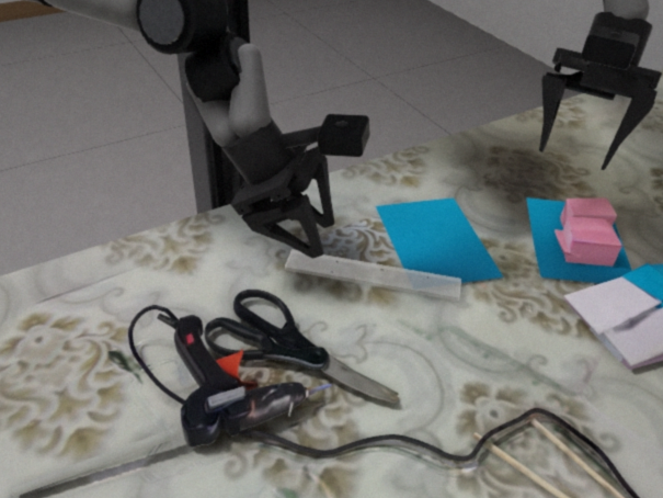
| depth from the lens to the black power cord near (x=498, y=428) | 536 mm |
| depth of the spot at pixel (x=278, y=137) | 600 mm |
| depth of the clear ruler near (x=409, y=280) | 677 mm |
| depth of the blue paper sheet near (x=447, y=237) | 741 mm |
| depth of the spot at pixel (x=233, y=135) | 592 mm |
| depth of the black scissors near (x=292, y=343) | 596 mm |
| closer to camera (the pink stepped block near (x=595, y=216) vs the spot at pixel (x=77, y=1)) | the spot at pixel (x=77, y=1) |
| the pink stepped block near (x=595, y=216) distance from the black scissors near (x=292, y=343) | 394 mm |
